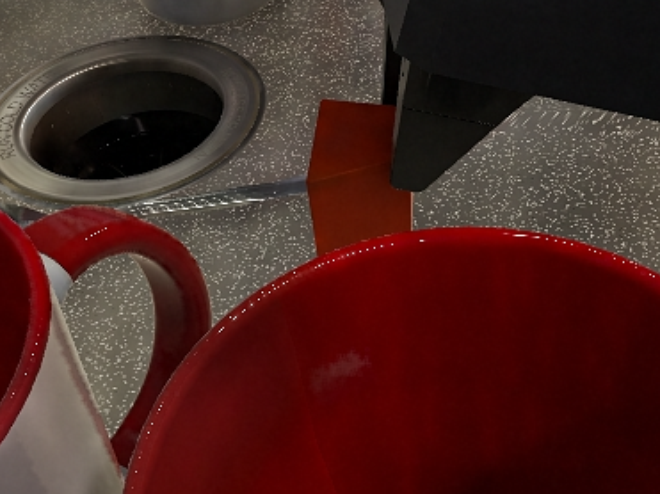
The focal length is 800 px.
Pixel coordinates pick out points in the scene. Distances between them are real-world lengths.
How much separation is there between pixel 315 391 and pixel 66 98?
29.9 centimetres

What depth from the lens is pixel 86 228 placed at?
0.163m

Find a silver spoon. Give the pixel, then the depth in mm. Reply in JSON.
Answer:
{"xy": [168, 208], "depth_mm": 304}

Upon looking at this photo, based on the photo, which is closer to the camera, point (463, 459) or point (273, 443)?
point (273, 443)

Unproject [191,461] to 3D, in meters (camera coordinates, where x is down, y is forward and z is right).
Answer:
(0.031, 0.115, -0.020)

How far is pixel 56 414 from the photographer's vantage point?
0.124 metres

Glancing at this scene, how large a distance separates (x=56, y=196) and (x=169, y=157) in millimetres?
95

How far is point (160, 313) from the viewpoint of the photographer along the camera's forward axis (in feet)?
0.670

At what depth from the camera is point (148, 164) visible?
1.393 feet

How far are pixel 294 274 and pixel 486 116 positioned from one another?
0.118 m

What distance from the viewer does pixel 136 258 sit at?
19.0 cm

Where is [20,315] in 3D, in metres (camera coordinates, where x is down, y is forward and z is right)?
(0.013, 0.158, -0.059)

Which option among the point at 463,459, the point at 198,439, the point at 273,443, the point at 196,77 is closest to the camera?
the point at 198,439

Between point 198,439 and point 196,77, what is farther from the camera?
point 196,77

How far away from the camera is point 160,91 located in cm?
41.2

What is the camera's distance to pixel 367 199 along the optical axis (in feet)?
0.838

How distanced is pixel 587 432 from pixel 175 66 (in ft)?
1.008

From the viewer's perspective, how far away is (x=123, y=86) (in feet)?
1.339
